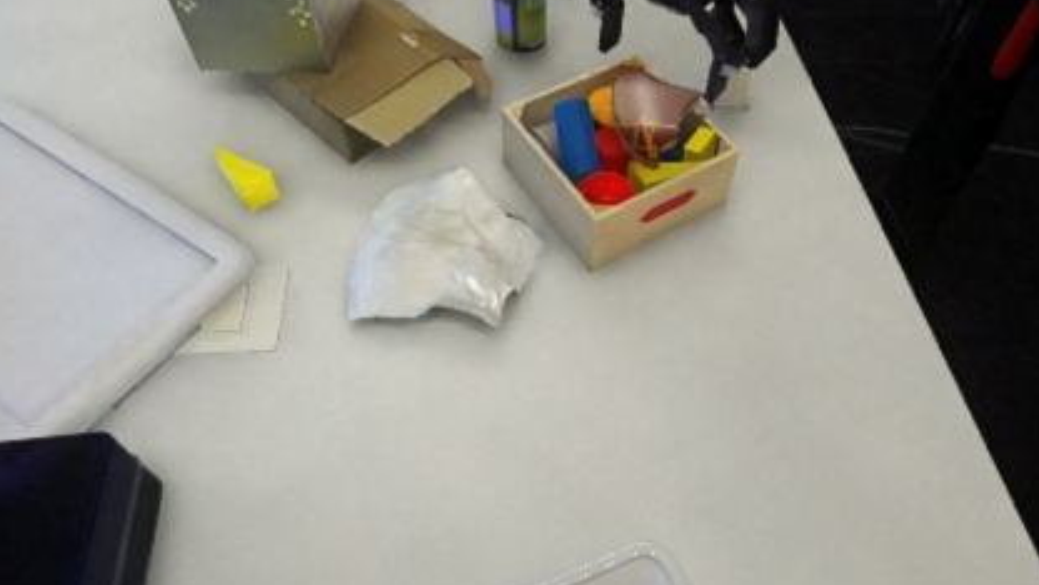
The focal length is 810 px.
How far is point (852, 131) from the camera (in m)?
1.788
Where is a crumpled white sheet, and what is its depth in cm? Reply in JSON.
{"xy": [478, 261], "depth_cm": 59.0}
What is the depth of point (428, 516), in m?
0.484
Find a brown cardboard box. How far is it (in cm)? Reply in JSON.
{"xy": [398, 78], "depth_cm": 66.5}
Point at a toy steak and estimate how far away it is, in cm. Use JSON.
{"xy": [655, 101], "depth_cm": 61.9}
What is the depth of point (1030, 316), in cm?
147.8
